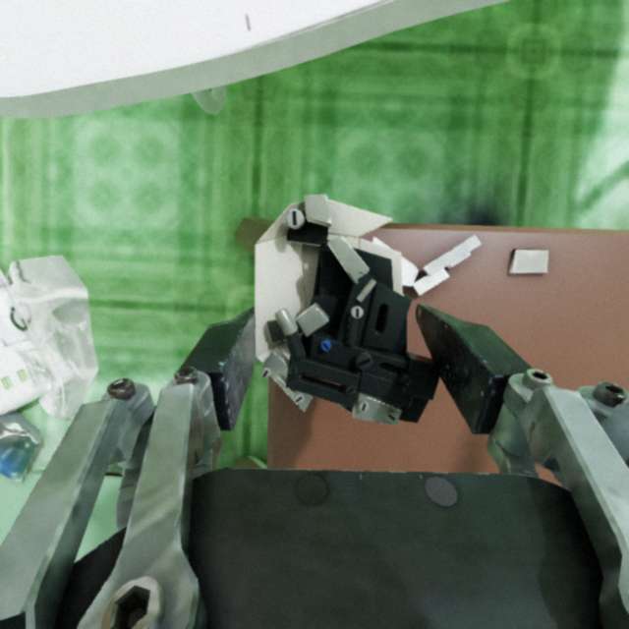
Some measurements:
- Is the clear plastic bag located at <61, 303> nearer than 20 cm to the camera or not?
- No.
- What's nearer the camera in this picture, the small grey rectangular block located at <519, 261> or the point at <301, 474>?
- The point at <301, 474>.
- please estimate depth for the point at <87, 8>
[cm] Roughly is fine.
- 9 cm.
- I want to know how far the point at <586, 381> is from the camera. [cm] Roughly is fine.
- 20 cm.
